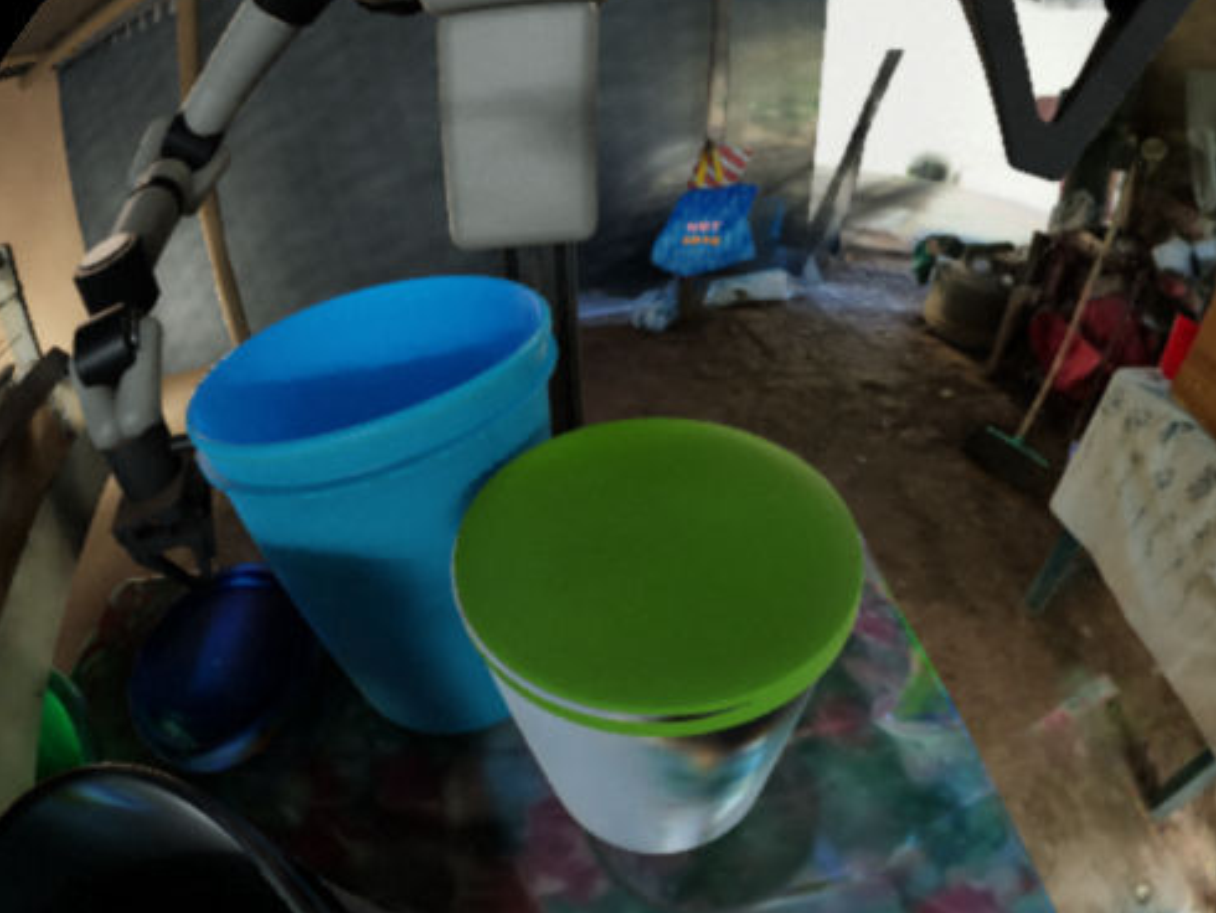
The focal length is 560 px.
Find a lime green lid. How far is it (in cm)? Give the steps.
Position in the image: (686, 556)
Endpoints: (454, 576), (863, 576)
Span in pixels = 863 - 454 = 409 px
True span ≈ 12.5 cm
Depth = focal length * true span / span in pixels = 560 * 12.5 / 409 = 17.1 cm
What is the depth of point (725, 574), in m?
0.164
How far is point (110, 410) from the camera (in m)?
0.229
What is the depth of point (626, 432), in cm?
22.1
